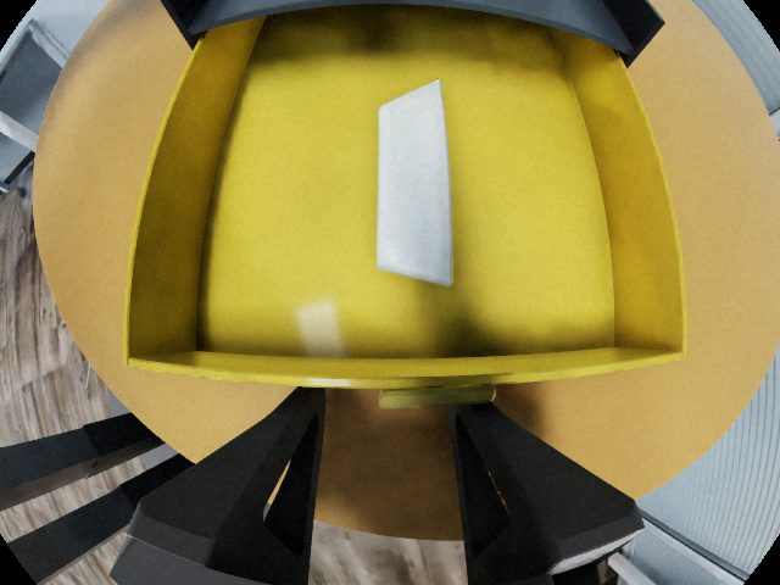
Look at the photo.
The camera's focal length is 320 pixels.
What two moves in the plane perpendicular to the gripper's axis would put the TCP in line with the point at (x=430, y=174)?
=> Move the gripper 1.8 cm right and 6.4 cm up.
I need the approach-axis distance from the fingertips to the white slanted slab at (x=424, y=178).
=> It's 4.9 cm.
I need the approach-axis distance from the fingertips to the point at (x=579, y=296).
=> It's 2.6 cm.
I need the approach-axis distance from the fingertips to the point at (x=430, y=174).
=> It's 5.0 cm.
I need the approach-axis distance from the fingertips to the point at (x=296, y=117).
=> It's 7.6 cm.
